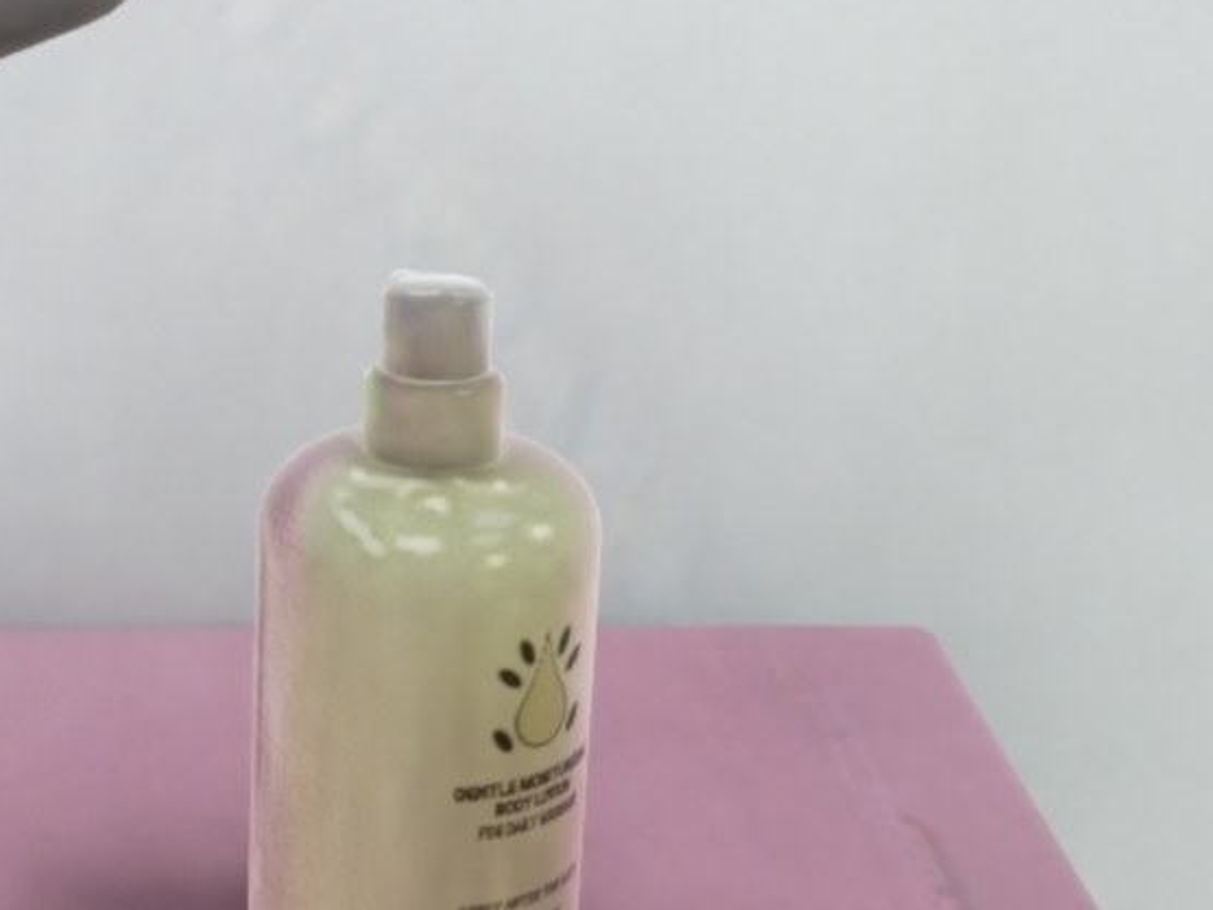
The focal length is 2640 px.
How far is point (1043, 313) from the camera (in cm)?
84.8
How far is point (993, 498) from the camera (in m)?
0.867
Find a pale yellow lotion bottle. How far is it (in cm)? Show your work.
Location: (424, 758)
Edges: (253, 650), (593, 672)
Apparent size = sqrt((593 - 253)**2 + (672 - 650)**2) = 341 px
Real size ~ 7.9 cm
Distance = focal length * real size / apparent size = 2640 * 7.9 / 341 = 61.2 cm
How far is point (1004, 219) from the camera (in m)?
0.839
